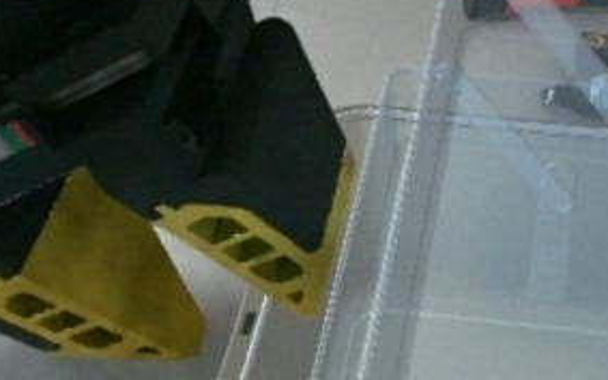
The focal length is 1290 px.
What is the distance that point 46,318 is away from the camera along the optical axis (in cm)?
32.1

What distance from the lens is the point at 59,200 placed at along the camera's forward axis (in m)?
0.318

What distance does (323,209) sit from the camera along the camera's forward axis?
0.294 m

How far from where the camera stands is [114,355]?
1.095 feet

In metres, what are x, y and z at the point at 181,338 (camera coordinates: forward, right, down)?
(0.337, -0.032, 0.039)

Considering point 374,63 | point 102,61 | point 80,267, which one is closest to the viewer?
point 102,61

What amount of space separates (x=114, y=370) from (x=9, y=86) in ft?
0.548

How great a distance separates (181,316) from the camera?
341 millimetres

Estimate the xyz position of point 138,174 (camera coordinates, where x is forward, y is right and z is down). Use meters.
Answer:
(0.264, -0.033, -0.003)

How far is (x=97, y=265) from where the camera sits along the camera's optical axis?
1.053 ft

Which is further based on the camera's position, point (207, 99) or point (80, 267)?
point (80, 267)

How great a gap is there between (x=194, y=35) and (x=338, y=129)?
57 mm

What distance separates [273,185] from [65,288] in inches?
2.50

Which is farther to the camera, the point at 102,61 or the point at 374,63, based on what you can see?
the point at 374,63

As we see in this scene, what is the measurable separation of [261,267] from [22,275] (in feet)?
0.178

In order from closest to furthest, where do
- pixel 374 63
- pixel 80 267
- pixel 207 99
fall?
pixel 207 99 < pixel 80 267 < pixel 374 63

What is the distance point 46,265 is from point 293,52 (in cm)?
7.7

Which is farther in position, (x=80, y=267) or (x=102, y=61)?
(x=80, y=267)

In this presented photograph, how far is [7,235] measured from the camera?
29.9 cm

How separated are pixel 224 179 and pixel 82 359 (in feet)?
0.538

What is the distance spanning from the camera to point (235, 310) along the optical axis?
424 millimetres

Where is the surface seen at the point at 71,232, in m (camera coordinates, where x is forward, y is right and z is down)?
(0.318, -0.056, 0.011)

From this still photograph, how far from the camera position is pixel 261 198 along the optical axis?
0.273 metres
